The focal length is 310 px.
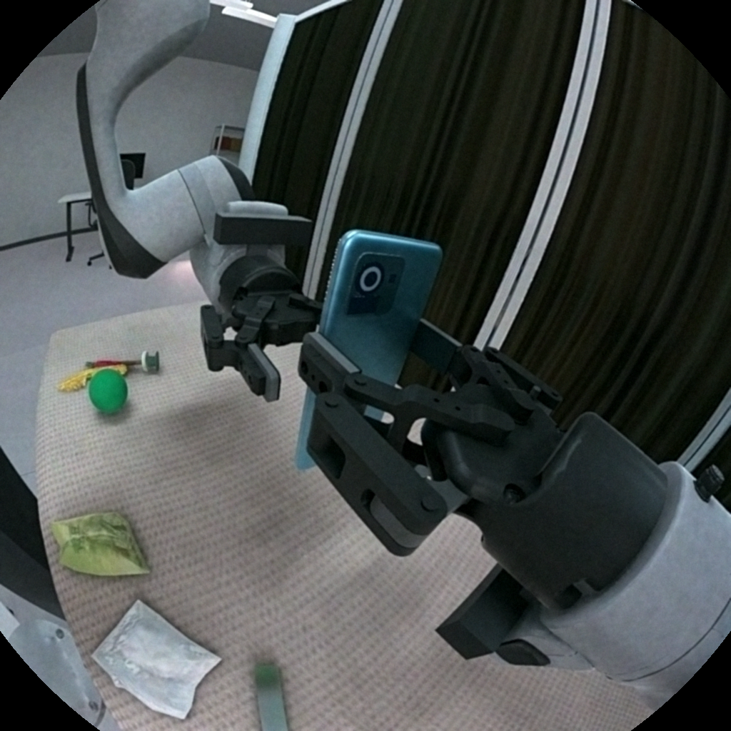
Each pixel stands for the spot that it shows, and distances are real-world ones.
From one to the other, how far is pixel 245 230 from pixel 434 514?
0.258 metres

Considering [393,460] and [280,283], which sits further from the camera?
[280,283]

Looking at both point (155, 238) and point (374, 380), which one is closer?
point (374, 380)

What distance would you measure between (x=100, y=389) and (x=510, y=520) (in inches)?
18.48

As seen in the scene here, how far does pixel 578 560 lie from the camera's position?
69 millimetres

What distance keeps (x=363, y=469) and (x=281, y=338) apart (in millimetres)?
169

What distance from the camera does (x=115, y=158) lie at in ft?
0.579

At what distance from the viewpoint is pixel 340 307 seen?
0.476 ft

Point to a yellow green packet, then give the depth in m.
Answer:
(98, 545), 0.186 m

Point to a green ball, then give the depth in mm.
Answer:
[106,397], 321 mm

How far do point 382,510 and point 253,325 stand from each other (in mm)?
167

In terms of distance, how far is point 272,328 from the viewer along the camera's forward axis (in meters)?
0.229

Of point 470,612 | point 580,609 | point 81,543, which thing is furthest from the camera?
point 81,543

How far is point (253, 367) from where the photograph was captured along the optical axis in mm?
181

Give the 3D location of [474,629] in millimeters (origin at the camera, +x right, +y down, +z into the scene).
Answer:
(48, 117, 96)

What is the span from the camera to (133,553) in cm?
21.1

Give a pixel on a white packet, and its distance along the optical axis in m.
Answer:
[188, 662], 0.147 m

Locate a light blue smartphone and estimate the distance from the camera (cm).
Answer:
(385, 272), 14.9 cm

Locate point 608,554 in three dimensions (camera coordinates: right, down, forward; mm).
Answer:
(76, 59, 64)

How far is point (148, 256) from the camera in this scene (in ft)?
0.826

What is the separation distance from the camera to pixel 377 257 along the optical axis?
0.140 metres
